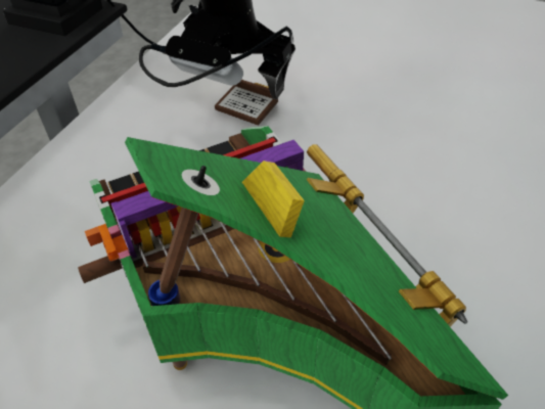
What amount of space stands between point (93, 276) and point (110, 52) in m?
2.07

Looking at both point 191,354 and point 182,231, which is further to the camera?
point 191,354

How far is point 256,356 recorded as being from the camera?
401 millimetres

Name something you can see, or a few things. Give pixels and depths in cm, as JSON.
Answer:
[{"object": "rail", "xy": [131, 209], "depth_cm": 38.5}, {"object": "lid", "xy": [274, 209], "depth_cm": 32.4}, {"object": "prop", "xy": [177, 239], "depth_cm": 34.2}, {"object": "pin", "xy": [387, 234], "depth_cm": 39.3}]

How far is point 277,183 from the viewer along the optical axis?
1.062 feet

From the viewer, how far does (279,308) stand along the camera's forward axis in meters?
0.38

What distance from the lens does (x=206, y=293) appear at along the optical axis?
1.274 feet

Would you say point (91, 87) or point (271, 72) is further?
point (91, 87)

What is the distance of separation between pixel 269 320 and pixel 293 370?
6.4 cm

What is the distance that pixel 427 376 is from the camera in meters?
0.34

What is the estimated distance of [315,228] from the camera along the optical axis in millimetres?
351

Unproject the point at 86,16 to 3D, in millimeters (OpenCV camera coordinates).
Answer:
(-273, -275, 748)

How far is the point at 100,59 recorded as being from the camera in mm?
2217

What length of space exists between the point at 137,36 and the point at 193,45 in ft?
6.44

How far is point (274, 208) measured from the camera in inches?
12.74

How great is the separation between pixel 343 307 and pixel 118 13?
608 mm

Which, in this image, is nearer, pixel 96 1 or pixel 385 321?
pixel 385 321

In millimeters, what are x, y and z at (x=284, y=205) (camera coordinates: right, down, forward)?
(8, 0, 317)
